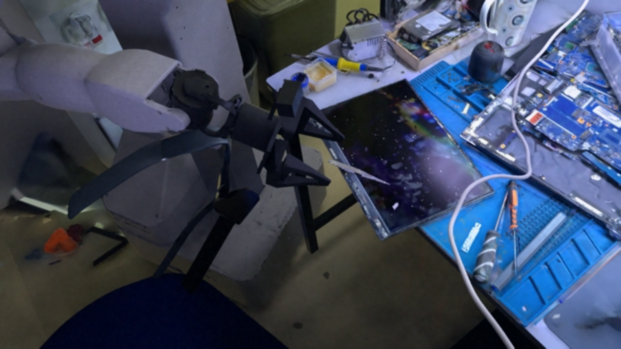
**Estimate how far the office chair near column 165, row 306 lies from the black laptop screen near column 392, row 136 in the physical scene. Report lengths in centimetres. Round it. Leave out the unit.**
67

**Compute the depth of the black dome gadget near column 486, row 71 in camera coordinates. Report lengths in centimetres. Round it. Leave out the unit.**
99

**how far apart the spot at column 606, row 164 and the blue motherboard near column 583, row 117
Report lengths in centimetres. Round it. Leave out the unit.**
9

